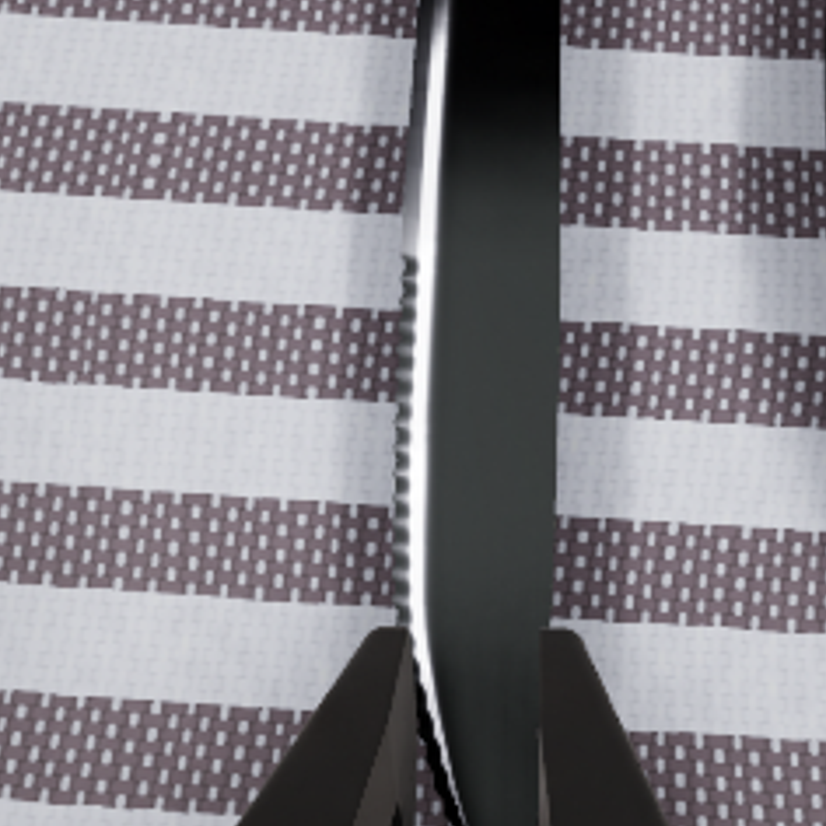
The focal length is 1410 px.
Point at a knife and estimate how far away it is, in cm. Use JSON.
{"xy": [470, 603], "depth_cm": 12.7}
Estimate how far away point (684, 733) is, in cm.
14.6
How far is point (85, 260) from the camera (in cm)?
15.8
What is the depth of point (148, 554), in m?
0.150
